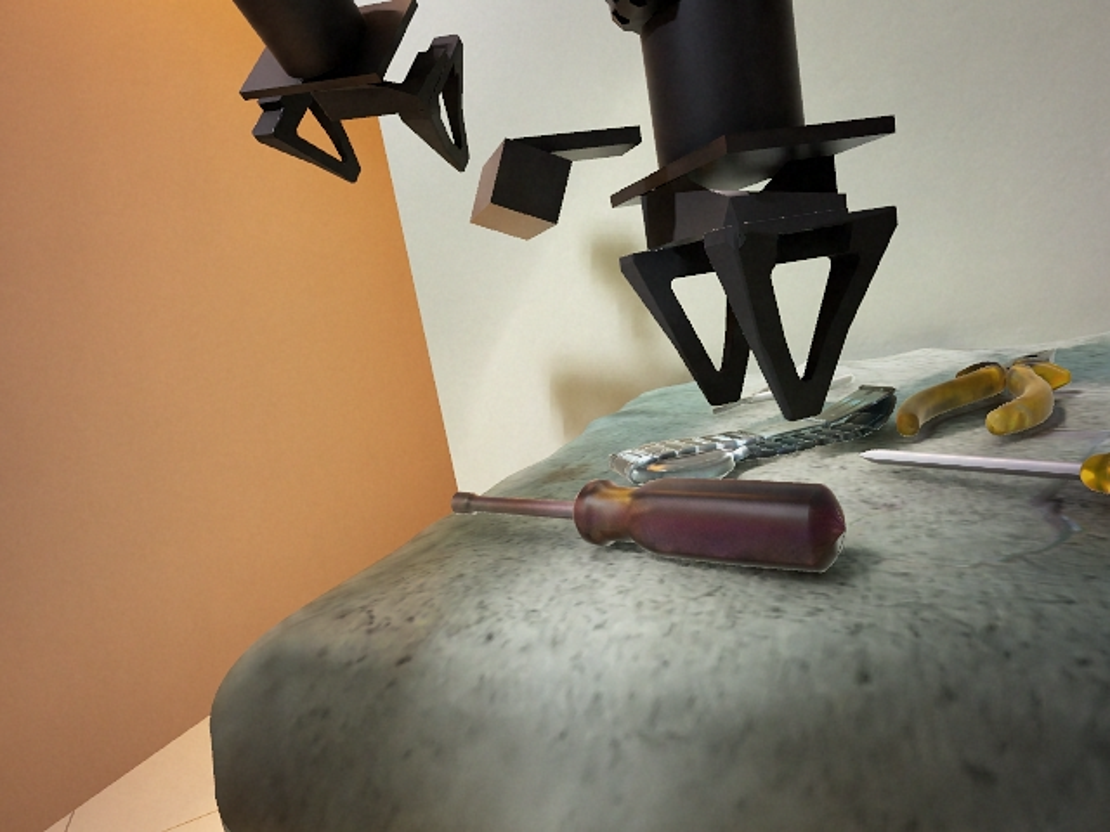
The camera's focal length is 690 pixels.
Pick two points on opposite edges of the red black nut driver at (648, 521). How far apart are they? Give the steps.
Actual span ~ 2.0 cm
Edge pixels: (646, 550), (651, 480)
Span in pixels = sqrt((651 - 646)**2 + (550 - 480)**2) = 70 px
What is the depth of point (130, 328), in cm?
162.8
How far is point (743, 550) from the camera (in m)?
0.171
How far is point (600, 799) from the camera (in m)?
0.137
